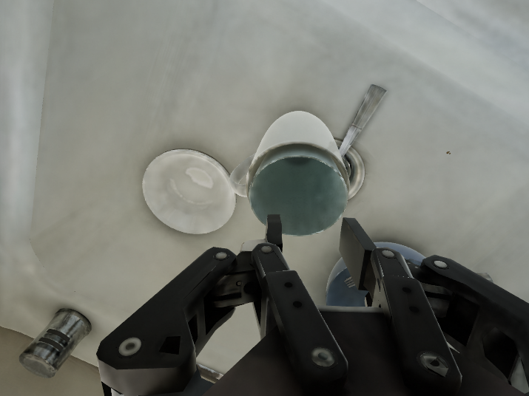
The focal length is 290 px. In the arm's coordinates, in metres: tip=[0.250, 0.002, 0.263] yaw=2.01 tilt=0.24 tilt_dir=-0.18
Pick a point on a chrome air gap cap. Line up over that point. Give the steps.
Chrome air gap cap: pixel (53, 355)
Spot straight below the gripper: (311, 129)
Offset right in the image ≈ -0.238 m
Offset up in the image ≈ -0.203 m
Image right, in the arm's axes = (cos(yaw), sin(yaw)) = (cos(2.01), sin(2.01)) = (-0.425, 0.905)
Image up, in the arm's axes = (-sin(yaw), cos(yaw)) = (-0.905, -0.425)
Move = offset right · image right + offset up · image up = -0.238 · (-0.425, 0.905) + (-0.203) · (-0.905, -0.425) = (0.285, -0.129) m
New position = tip + move = (0.250, 0.002) + (0.285, -0.129) = (0.535, -0.127) m
Distance to move = √(0.285² + (-0.129)²) = 0.313 m
Lined up before the move (within 0.02 m)? 0.313 ≥ 0.02, so no
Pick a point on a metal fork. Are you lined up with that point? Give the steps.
Metal fork: pixel (366, 112)
Spot straight below the gripper: (311, 129)
Offset right in the image ≈ 0.068 m
Offset up in the image ≈ 0.012 m
Image right, in the arm's axes = (cos(yaw), sin(yaw)) = (cos(2.01), sin(2.01)) = (-0.425, 0.905)
Image up, in the arm's axes = (-sin(yaw), cos(yaw)) = (-0.905, -0.425)
Move = offset right · image right + offset up · image up = 0.068 · (-0.425, 0.905) + 0.012 · (-0.905, -0.425) = (-0.040, 0.056) m
New position = tip + move = (0.250, 0.002) + (-0.040, 0.056) = (0.210, 0.058) m
Distance to move = √((-0.040)² + 0.056²) = 0.069 m
Lined up (within 0.02 m)? 0.069 ≥ 0.02, so no
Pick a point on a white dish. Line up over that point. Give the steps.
White dish: pixel (184, 205)
Spot straight below the gripper: (311, 129)
Offset right in the image ≈ -0.183 m
Offset up in the image ≈ -0.150 m
Image right, in the arm's axes = (cos(yaw), sin(yaw)) = (cos(2.01), sin(2.01)) = (-0.425, 0.905)
Image up, in the arm's axes = (-sin(yaw), cos(yaw)) = (-0.905, -0.425)
Move = offset right · image right + offset up · image up = -0.183 · (-0.425, 0.905) + (-0.150) · (-0.905, -0.425) = (0.214, -0.102) m
New position = tip + move = (0.250, 0.002) + (0.214, -0.102) = (0.464, -0.100) m
Distance to move = √(0.214² + (-0.102)²) = 0.237 m
Lined up before the move (within 0.02 m)? 0.237 ≥ 0.02, so no
